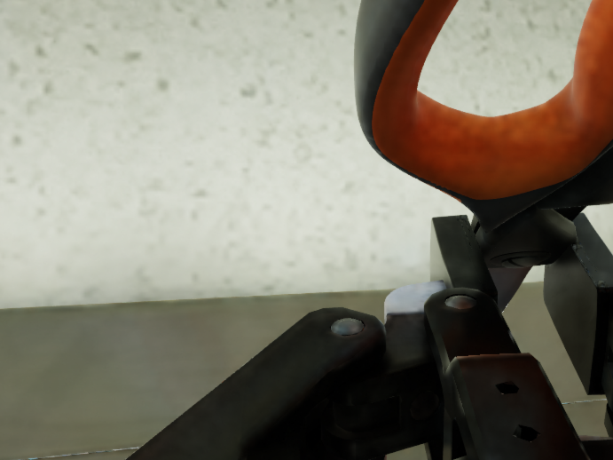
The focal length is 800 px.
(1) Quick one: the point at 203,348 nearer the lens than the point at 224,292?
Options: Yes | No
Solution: Yes
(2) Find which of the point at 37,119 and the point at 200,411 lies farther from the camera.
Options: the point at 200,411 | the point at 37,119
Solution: the point at 37,119
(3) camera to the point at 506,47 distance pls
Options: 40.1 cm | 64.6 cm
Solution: 64.6 cm
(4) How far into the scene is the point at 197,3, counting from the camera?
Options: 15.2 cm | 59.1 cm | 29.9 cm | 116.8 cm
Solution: 59.1 cm
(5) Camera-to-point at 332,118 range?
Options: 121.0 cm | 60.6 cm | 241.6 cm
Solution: 60.6 cm
